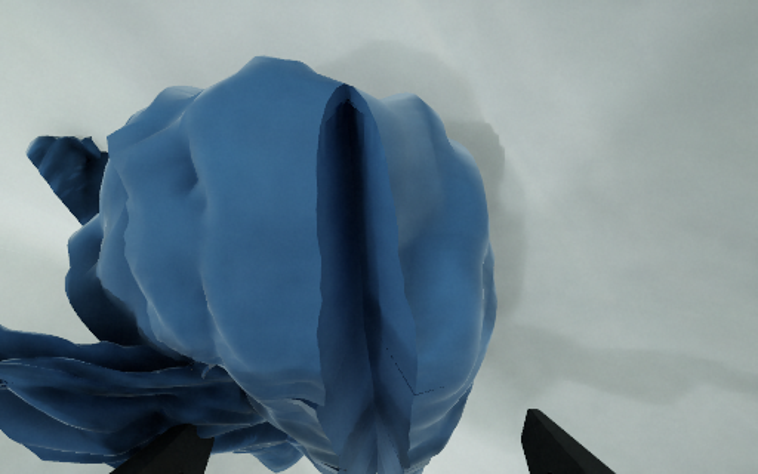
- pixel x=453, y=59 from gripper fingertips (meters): 0.101
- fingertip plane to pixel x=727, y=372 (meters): 0.007
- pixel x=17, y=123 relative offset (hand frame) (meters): 0.115 left, 0.083 up, 0.044 forward
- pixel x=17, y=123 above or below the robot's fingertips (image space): above
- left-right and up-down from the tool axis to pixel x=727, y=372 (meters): 0.110 right, 0.013 up
